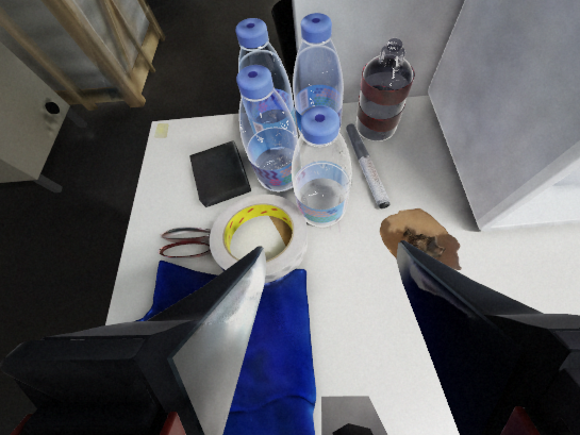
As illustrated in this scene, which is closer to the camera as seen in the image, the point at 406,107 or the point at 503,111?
the point at 503,111

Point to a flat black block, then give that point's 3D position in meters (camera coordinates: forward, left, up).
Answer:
(212, 172), at (0.378, 0.102, 0.062)

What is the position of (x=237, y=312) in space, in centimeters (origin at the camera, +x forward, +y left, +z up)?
(9.5, 1.7, -3.3)

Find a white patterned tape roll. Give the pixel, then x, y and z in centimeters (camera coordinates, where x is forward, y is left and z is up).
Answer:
(219,239), at (31.5, 7.7, -2.5)

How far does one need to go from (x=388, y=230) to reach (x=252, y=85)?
226 mm

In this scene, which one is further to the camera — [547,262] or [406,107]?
[406,107]

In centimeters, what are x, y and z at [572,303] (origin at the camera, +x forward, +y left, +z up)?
(26.5, -31.3, -9.5)

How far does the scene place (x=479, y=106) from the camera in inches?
10.92

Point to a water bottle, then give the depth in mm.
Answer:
(258, 116), 260 mm

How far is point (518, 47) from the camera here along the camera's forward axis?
0.715 feet

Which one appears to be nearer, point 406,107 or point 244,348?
point 244,348

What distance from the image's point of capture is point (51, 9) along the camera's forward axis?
1155 mm

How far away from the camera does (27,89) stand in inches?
50.06

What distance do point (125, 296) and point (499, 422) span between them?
374mm

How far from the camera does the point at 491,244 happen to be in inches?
11.96

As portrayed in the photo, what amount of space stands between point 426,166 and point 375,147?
0.255 ft

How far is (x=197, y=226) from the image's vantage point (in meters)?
0.368

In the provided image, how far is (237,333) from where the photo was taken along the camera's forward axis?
0.314 feet

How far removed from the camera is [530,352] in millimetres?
51

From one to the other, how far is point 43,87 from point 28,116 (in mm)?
178
